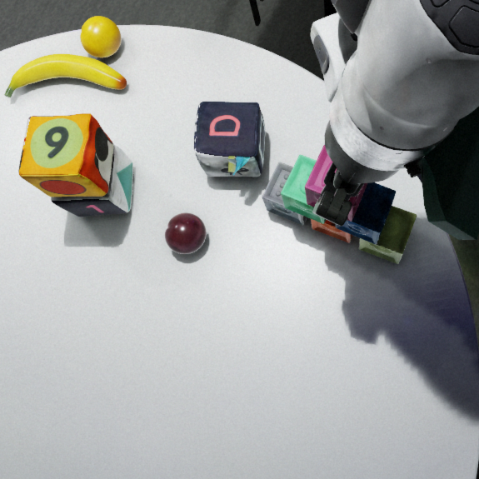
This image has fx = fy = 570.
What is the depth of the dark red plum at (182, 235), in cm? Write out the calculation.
True size ≈ 5.2 cm
Edges: (170, 248), (199, 219)
Size in the image = √((199 - 170)² + (248 - 219)²) = 41 px
Depth = focal length × true size / size in the image = 570 × 5.2 / 41 = 72.3 cm
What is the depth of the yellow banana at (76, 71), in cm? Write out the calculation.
True size ≈ 15.4 cm
Edges: (12, 77), (114, 69)
Size in the image = √((114 - 12)² + (77 - 69)²) = 102 px
Depth = focal length × true size / size in the image = 570 × 15.4 / 102 = 86.1 cm
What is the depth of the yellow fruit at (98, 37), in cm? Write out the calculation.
True size ≈ 5.8 cm
Edges: (86, 50), (114, 23)
Size in the image = √((114 - 86)² + (50 - 23)²) = 39 px
Depth = focal length × true size / size in the image = 570 × 5.8 / 39 = 84.8 cm
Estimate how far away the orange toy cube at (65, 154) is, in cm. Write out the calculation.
True size ≈ 10.5 cm
Edges: (21, 154), (112, 154)
Size in the image = 112 - 21 = 91 px
Depth = focal length × true size / size in the image = 570 × 10.5 / 91 = 65.8 cm
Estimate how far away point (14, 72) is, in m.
0.89
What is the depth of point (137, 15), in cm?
183.6
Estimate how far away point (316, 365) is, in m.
0.69
